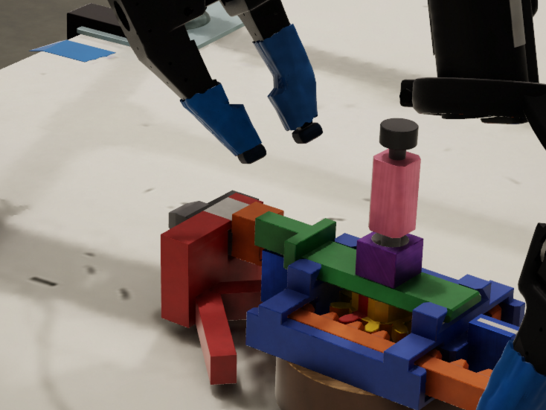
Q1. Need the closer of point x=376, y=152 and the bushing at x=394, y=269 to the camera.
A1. the bushing at x=394, y=269

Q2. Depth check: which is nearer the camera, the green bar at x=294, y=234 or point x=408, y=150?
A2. the green bar at x=294, y=234

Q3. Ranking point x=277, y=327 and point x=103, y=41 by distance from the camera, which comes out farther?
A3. point x=103, y=41

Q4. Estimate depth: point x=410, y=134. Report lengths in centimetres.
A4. roughly 84.3 centimetres

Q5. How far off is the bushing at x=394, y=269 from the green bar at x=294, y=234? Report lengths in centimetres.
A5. roughly 5.5 centimetres

